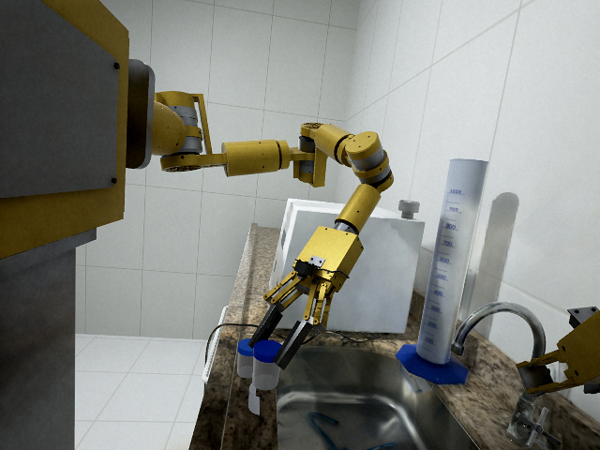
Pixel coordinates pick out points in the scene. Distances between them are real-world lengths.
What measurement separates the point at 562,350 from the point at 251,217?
6.527 feet

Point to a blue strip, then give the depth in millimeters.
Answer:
(331,420), 707 millimeters

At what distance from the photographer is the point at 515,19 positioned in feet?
2.264

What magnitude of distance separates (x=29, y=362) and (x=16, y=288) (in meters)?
0.081

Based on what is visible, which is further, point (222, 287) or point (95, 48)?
point (222, 287)

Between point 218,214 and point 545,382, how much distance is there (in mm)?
2021

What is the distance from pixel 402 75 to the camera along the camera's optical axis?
126.8 centimetres

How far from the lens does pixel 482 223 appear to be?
732mm

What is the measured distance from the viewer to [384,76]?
147.2 centimetres

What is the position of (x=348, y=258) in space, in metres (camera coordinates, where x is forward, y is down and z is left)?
(0.515, 0.054, -0.079)

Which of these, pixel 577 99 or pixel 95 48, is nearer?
pixel 95 48

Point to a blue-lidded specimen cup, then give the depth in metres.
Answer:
[269,374], 0.455 metres

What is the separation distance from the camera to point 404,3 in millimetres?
1320

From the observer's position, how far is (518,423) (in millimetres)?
488

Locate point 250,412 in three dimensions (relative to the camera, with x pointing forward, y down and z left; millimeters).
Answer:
(499, 298, 78)

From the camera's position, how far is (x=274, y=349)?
0.467 m

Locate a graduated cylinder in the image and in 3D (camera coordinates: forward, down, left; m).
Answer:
(445,269), at (0.636, 0.090, -0.295)

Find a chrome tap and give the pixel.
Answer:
(457, 347)

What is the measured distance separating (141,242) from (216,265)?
0.527m

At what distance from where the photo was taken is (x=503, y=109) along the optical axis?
69.8 centimetres
